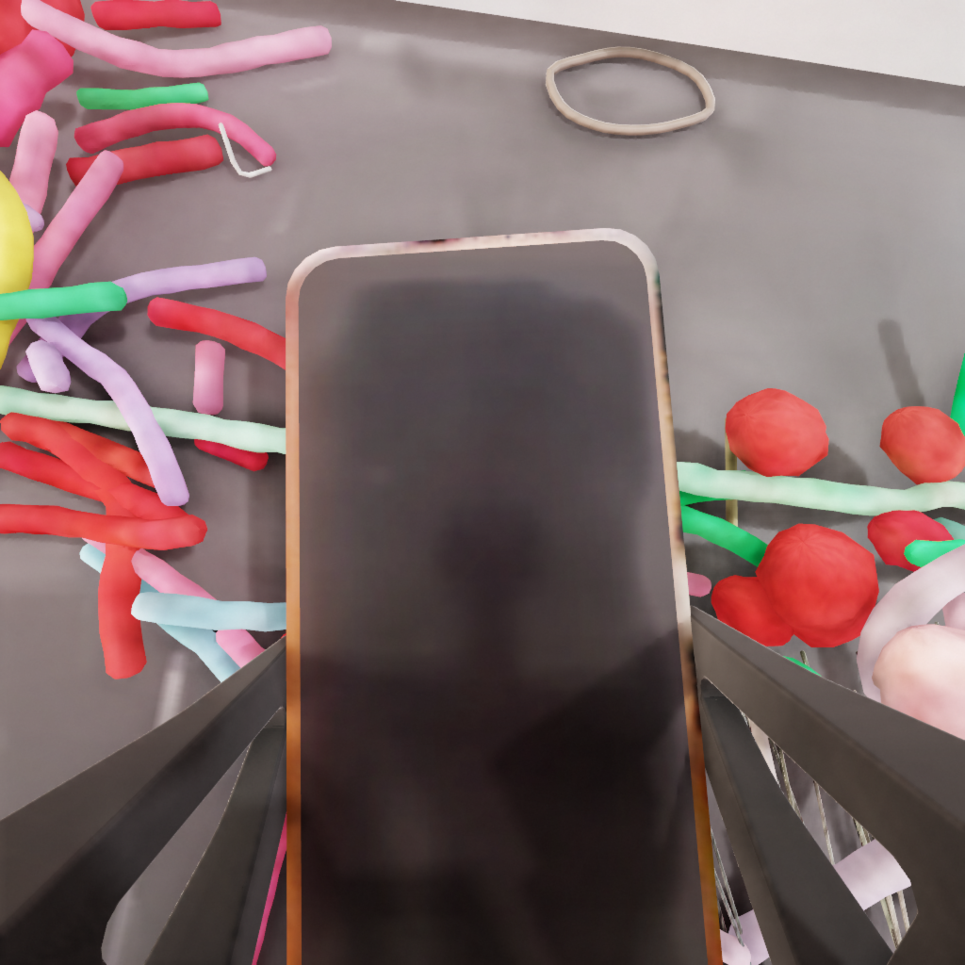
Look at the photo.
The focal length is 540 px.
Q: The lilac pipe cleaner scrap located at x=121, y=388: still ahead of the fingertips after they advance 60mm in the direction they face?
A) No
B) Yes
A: A
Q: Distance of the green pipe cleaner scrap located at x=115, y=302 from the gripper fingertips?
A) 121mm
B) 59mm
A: A
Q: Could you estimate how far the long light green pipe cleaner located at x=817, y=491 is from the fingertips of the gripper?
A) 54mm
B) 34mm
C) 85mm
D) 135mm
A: C
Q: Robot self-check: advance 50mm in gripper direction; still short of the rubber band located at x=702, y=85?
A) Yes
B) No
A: A
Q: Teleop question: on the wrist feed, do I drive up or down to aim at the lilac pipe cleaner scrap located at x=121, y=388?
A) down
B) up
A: B
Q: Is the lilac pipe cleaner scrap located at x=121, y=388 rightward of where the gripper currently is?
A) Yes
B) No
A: B
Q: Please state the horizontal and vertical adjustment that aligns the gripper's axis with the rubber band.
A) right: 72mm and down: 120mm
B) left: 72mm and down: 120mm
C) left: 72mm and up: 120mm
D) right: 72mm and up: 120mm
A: D
